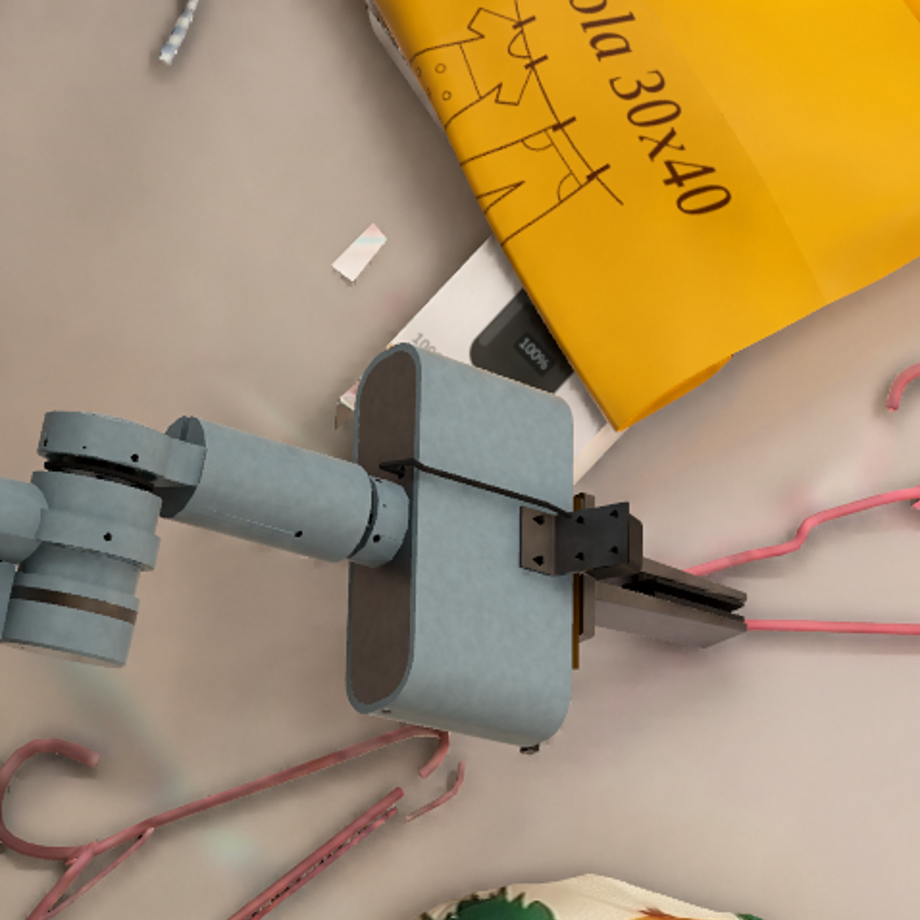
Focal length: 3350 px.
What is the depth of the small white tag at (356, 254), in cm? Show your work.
Real size ≈ 2.7 cm
Edges: (342, 272), (378, 229)
Size in the image = sqrt((378 - 342)^2 + (272 - 229)^2) = 56 px
Distance from the camera = focal length * real size / size in the image = 3350 * 2.7 / 56 = 161.5 cm
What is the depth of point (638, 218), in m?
1.52
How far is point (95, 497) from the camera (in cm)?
127.6
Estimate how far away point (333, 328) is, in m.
1.56
